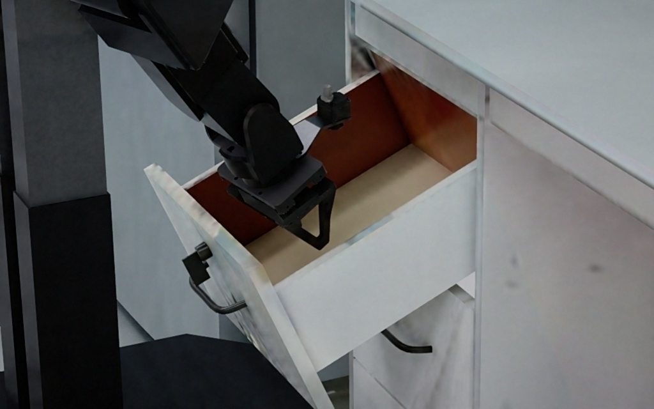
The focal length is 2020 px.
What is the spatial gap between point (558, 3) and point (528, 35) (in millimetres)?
110

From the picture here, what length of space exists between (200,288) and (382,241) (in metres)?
0.23

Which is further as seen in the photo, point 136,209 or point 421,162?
point 136,209

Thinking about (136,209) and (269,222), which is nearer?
(269,222)

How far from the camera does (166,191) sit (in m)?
2.10

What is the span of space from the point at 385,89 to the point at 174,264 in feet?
2.04

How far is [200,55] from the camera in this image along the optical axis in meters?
1.72

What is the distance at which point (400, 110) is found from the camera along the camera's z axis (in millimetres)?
2233

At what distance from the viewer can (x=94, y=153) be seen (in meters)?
1.88

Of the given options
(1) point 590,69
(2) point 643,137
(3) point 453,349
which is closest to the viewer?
(2) point 643,137

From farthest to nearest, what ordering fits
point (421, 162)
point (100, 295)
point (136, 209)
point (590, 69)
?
1. point (136, 209)
2. point (421, 162)
3. point (100, 295)
4. point (590, 69)

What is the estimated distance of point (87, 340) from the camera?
1.94 meters

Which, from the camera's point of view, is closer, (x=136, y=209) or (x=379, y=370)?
(x=379, y=370)

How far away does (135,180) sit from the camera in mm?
2834

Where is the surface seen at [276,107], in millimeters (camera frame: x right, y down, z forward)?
(-48, -92, 1917)

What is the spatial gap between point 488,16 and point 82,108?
404 mm

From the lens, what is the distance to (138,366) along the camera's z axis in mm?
2340

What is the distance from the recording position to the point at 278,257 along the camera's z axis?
2.18 meters

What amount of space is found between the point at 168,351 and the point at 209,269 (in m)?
0.27

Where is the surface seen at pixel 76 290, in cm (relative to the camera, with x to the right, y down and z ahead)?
(-23.7, 8.1, 191.6)

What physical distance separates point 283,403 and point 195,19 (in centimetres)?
67.3

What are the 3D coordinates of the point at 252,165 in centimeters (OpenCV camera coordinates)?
(-7.0, -3.7, 191.5)

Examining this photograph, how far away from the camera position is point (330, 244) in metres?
2.16
